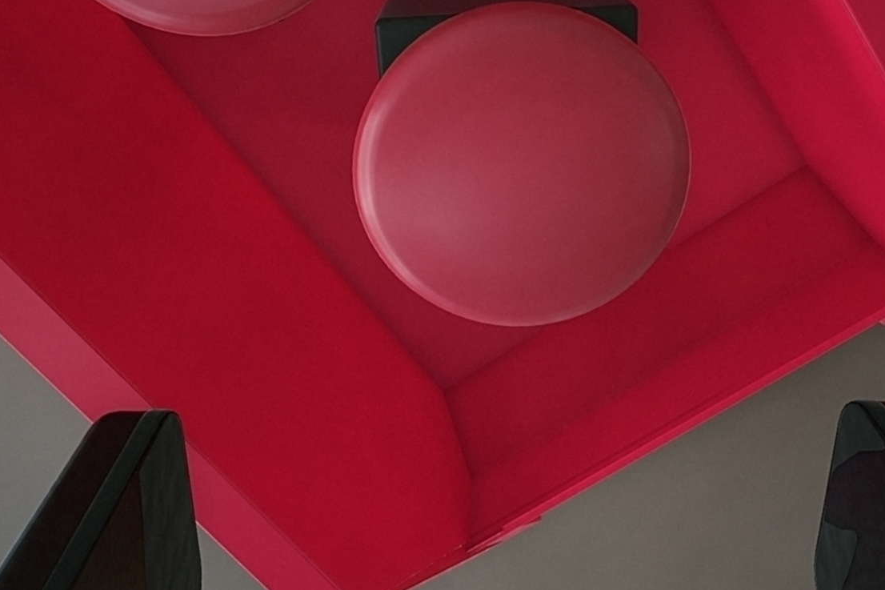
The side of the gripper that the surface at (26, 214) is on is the left.
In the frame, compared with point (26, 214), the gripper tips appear lower.
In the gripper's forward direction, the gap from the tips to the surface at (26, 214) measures 0.04 m.
